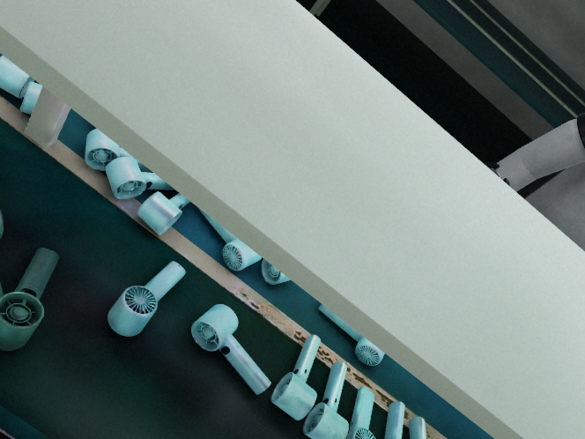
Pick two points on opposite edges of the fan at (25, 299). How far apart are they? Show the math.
True size ≈ 4.6 cm
Opposite edges: (12, 291), (44, 312)
Apparent size = sqrt((44 - 12)^2 + (312 - 291)^2) = 38 px
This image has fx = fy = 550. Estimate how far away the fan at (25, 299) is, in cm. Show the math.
Depth = focal length * true size / apparent size = 550 * 4.6 / 38 = 66.6 cm
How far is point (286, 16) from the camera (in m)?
0.606
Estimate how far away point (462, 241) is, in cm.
53.9
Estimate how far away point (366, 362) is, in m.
1.029
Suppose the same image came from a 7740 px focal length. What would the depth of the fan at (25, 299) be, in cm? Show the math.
Depth = focal length * true size / apparent size = 7740 * 4.6 / 38 = 936.9 cm
